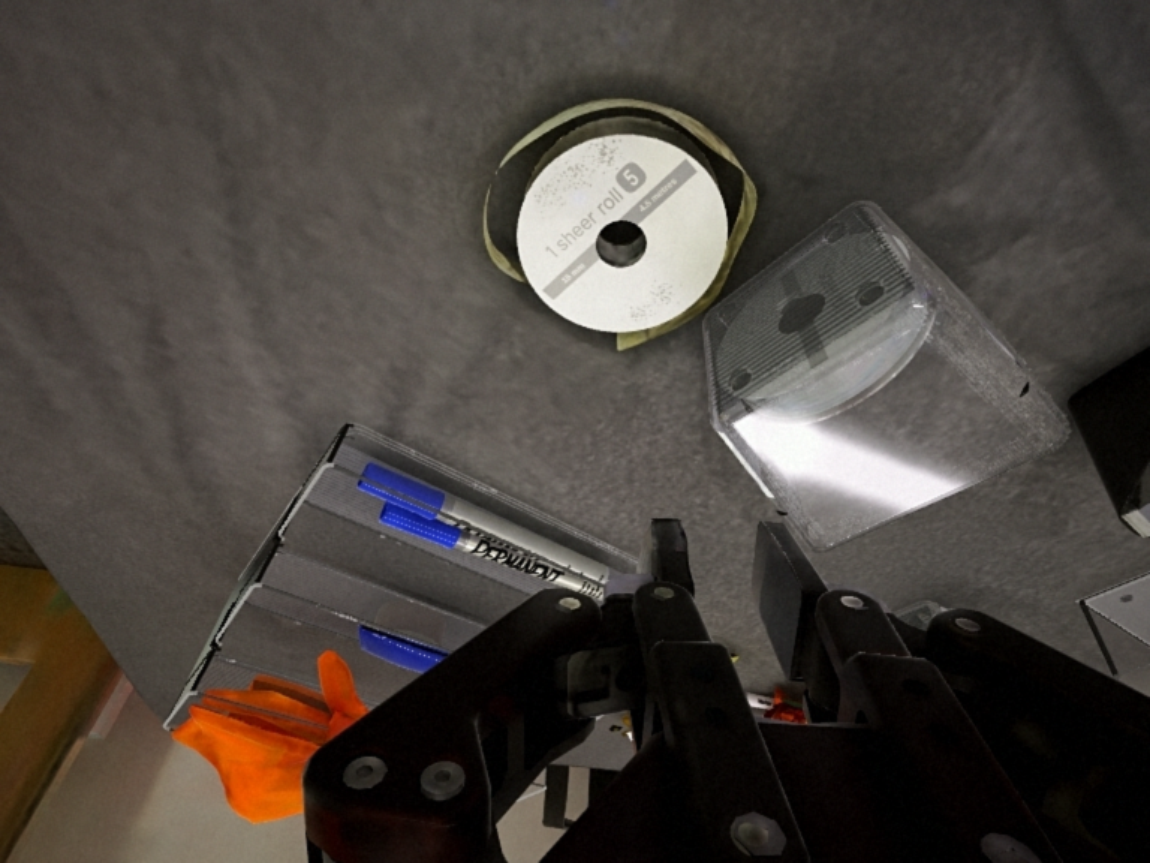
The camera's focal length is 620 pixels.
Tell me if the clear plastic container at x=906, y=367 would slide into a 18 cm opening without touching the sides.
yes
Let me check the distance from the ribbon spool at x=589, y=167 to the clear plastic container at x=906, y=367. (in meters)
0.128 m
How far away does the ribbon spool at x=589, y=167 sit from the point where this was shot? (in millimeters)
223 mm
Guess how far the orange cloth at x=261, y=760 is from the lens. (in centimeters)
37.0 cm
